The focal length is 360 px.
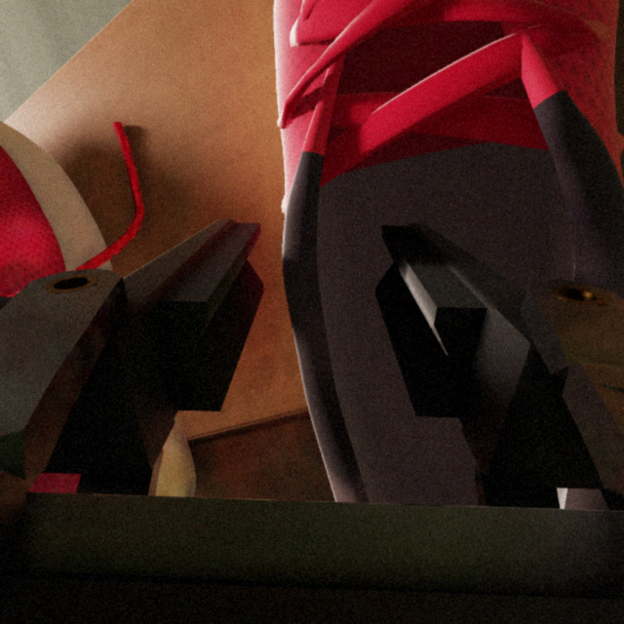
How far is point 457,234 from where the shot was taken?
13.5 cm

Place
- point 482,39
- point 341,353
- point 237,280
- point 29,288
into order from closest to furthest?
point 29,288 → point 482,39 → point 237,280 → point 341,353

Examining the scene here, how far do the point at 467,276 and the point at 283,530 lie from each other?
54mm

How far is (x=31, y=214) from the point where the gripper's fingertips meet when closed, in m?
0.183

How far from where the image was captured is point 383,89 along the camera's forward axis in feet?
0.227

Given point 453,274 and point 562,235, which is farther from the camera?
point 562,235

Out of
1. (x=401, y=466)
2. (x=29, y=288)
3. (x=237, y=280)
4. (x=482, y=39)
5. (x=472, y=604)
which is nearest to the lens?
(x=472, y=604)

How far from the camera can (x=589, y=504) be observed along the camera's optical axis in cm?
7.2

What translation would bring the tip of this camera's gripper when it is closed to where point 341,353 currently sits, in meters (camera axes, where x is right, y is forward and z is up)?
(0.008, 0.024, -0.031)

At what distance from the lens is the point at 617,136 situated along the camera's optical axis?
0.058 m

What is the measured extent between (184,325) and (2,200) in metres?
0.202

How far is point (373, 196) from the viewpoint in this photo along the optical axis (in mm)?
145

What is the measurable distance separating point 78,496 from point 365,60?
0.282 feet

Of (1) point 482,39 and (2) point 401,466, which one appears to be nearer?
(1) point 482,39

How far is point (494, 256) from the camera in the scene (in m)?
0.132

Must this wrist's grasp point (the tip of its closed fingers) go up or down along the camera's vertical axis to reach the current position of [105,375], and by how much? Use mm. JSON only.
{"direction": "down", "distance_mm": 23}

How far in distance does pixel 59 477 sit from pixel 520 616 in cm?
20.4

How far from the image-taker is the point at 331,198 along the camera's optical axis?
0.134 meters

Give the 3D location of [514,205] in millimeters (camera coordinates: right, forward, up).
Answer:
(73, 128, 38)

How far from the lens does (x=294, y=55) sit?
7.3 centimetres

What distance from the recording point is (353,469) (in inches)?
3.64

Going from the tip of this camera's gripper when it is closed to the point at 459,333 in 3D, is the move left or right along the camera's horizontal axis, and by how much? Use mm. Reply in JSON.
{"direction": "right", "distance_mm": 20}

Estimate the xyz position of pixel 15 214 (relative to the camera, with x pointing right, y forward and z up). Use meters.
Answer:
(-0.156, 0.188, 0.051)

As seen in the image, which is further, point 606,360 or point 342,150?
point 342,150

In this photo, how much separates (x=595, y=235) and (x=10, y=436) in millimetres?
79

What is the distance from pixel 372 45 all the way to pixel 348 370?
0.101 m

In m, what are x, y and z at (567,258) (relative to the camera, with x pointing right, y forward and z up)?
(0.068, 0.094, 0.014)
